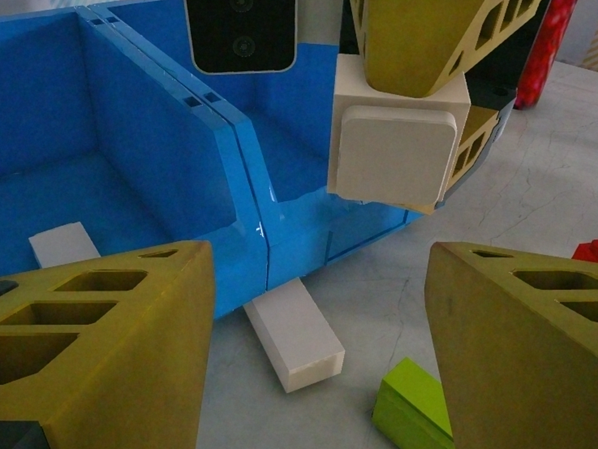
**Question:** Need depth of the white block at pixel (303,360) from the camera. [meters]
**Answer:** 0.257

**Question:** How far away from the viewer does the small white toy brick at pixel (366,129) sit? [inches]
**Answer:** 4.8

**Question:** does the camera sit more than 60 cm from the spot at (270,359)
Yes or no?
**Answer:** No

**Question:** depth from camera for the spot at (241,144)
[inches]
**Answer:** 10.2

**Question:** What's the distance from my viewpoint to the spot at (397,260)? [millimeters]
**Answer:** 354

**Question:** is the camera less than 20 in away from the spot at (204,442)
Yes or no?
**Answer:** Yes

